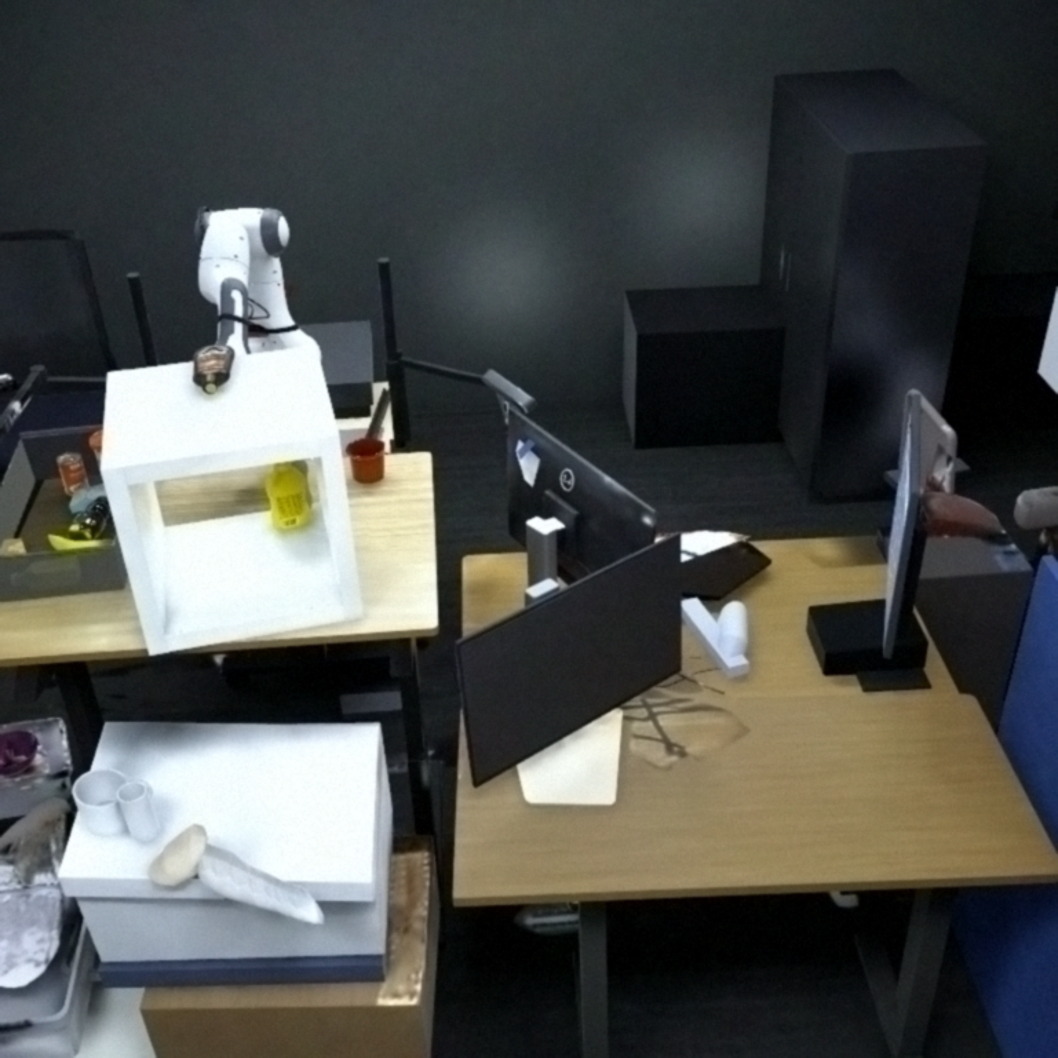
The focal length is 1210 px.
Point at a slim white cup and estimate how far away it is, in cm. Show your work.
Position in the image: (143, 825)
Opposite edges: (127, 782), (150, 841)
Apparent size = sqrt((150 - 127)**2 + (841 - 782)**2) = 63 px
Real size ~ 10.7 cm
Depth = focal length * real size / apparent size = 1210 * 10.7 / 63 = 205.5 cm
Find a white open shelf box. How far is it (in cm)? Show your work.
Position in the image: (281, 420)
Opposite edges: (209, 394), (252, 636)
Apparent size = sqrt((252 - 209)**2 + (636 - 394)**2) = 246 px
Real size ~ 46.7 cm
Depth = focal length * real size / apparent size = 1210 * 46.7 / 246 = 229.7 cm
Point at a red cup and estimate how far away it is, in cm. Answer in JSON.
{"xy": [372, 467], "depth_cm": 276.2}
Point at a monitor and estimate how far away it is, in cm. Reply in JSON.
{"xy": [553, 659], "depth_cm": 224.8}
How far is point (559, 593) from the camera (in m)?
2.192
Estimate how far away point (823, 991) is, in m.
2.822
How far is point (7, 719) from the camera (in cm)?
367.5
